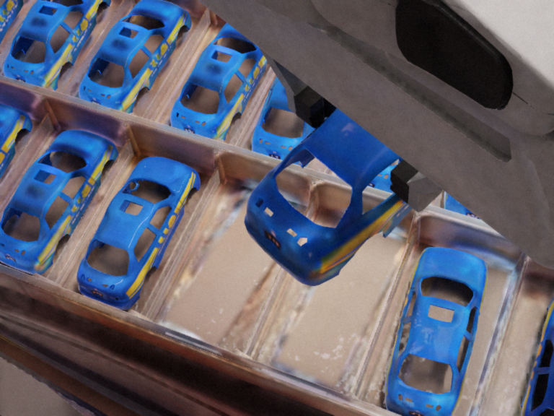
What is the depth value of the spot at pixel column 315, row 314? Round it.
Answer:
57 centimeters
distance camera the spot at pixel column 552, row 386
Round it.
Answer:
49 centimeters
The spot at pixel column 5, row 219 or the spot at pixel column 315, row 1: which one is nearer the camera?
Answer:
The spot at pixel column 315, row 1
Now find how far the spot at pixel column 315, row 314 is from the spot at pixel column 373, row 217. Round it.
Answer:
27 centimeters
distance camera the spot at pixel column 473, row 411
Round it.
Answer:
53 centimeters
